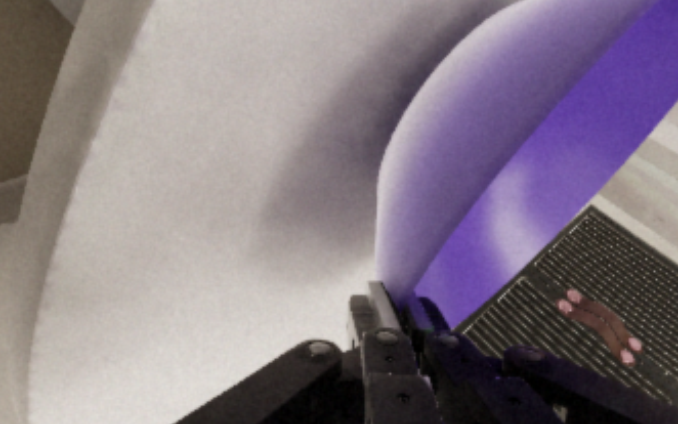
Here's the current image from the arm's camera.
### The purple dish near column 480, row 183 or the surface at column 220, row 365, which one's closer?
The purple dish near column 480, row 183.

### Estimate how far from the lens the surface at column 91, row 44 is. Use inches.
3.8 in.

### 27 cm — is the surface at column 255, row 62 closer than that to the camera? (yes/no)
Yes.

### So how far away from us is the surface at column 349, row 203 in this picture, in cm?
21.8 cm.

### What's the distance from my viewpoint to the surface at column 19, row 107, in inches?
31.3 in.

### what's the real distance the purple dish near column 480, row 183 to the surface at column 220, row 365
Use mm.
186 mm.

